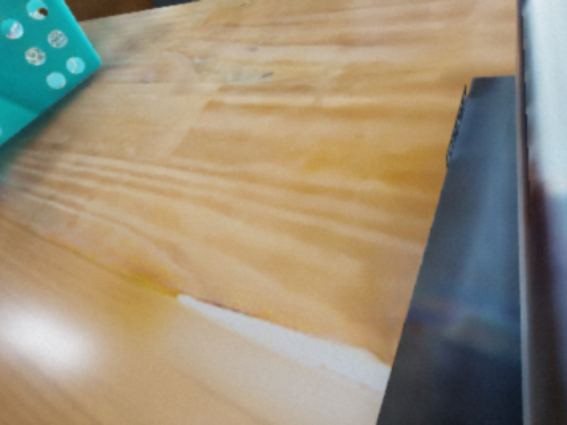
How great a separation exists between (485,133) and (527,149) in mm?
56

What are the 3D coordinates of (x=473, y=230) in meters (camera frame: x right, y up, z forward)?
(0.050, -0.005, 0.109)

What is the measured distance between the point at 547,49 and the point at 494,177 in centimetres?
4.2

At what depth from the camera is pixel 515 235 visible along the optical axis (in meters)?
0.104

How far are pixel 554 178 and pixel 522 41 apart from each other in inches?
1.58

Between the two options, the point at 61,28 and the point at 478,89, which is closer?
the point at 478,89

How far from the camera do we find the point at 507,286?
0.321ft

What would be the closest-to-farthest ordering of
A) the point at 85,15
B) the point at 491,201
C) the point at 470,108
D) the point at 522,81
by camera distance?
the point at 522,81 < the point at 491,201 < the point at 470,108 < the point at 85,15

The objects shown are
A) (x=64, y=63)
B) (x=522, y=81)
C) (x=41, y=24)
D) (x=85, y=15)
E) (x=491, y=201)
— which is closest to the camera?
(x=522, y=81)

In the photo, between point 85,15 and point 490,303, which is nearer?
point 490,303

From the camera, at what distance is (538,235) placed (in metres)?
0.063

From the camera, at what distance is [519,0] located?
9.8 cm

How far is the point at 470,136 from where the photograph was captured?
0.127 metres

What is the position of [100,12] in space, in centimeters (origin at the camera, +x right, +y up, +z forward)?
(-70.1, 76.4, 156.2)

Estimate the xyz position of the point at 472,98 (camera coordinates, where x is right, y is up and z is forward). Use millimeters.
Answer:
(62, 37, 135)

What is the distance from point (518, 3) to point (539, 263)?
0.235 ft

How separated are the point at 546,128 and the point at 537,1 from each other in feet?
0.124

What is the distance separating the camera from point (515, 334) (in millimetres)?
92

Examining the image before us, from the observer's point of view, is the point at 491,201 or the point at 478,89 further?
the point at 478,89

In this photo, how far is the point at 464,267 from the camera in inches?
4.12

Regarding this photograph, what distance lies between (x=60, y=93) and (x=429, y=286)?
394 mm

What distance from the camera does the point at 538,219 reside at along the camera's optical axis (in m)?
0.064

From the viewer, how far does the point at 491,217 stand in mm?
109
